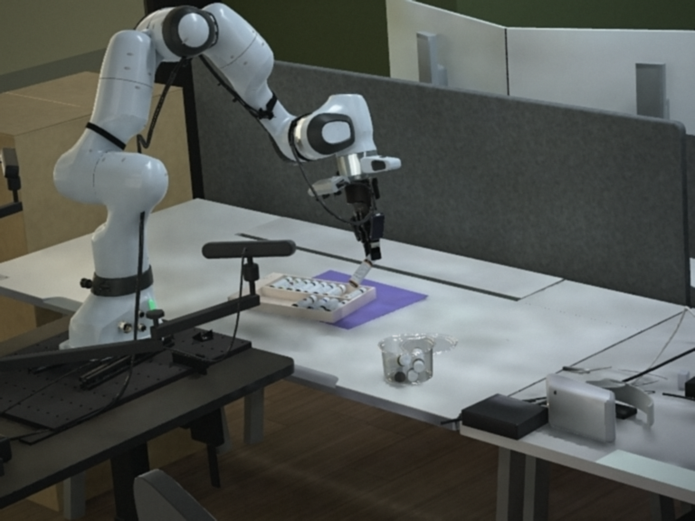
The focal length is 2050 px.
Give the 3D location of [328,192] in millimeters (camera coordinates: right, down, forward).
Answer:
(-39, -144, 4338)

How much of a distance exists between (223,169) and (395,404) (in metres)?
1.56

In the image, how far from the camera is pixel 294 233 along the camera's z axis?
5.16m

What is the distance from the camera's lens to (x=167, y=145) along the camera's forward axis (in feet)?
17.86

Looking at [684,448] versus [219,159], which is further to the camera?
[219,159]

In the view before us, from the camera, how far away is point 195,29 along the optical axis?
4099 mm

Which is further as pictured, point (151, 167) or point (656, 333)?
point (656, 333)

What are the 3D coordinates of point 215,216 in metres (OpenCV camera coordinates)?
(-0.343, -0.114, 5.357)

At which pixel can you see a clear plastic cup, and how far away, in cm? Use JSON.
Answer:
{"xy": [410, 371], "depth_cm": 411.1}

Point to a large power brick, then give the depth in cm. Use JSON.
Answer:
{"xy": [516, 418], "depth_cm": 384.3}

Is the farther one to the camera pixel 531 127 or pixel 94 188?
pixel 531 127

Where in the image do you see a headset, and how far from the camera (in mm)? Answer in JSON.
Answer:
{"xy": [596, 411], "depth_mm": 3773}

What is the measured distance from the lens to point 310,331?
14.664ft

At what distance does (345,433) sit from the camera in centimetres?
576.8

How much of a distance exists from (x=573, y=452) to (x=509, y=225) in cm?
112.1

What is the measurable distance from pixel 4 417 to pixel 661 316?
1.42 metres

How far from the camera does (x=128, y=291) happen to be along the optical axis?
413.5 cm

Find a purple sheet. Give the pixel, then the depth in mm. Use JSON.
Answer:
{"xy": [385, 292], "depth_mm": 4676}

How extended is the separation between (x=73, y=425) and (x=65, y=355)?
276 millimetres

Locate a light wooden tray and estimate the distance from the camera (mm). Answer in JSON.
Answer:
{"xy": [273, 297], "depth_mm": 4679}

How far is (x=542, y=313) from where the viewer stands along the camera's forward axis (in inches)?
176.36

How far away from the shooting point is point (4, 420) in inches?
156.23
